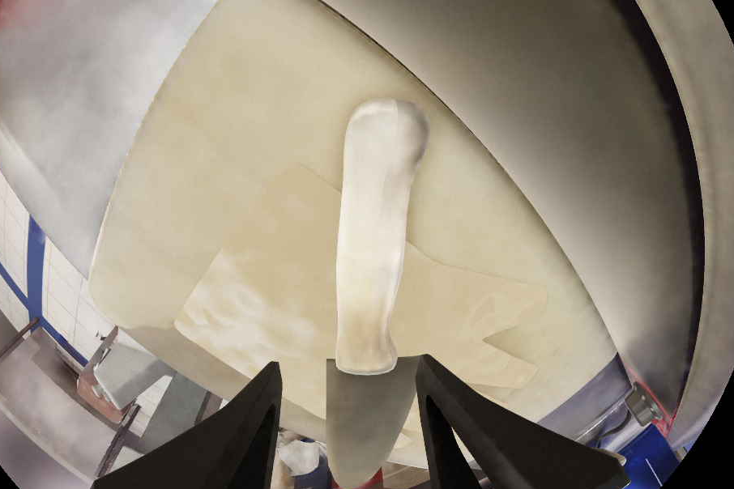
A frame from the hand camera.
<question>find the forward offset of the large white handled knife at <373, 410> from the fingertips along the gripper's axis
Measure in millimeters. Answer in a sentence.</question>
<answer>The along-axis distance from the fingertips to the large white handled knife at <373, 410> works out to 41 millimeters.</answer>
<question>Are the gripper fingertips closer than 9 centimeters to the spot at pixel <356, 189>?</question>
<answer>yes</answer>
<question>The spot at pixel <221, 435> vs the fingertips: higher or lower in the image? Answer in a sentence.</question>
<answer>The spot at pixel <221, 435> is lower in the image.</answer>
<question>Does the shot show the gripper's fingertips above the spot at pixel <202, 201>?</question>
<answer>No.</answer>
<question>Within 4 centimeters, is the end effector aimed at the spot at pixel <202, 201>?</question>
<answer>no</answer>
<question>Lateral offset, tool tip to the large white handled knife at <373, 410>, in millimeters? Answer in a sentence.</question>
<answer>The side offset from the fingertips to the large white handled knife at <373, 410> works out to 19 millimeters right.</answer>
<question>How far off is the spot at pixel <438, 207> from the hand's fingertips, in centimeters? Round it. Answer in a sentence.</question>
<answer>The separation between the fingertips and the spot at pixel <438, 207> measures 8 centimeters.</answer>
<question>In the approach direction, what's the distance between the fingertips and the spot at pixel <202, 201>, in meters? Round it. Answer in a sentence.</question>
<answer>In the pointing direction, the distance still to close between the jaws and the spot at pixel <202, 201> is 0.04 meters.</answer>
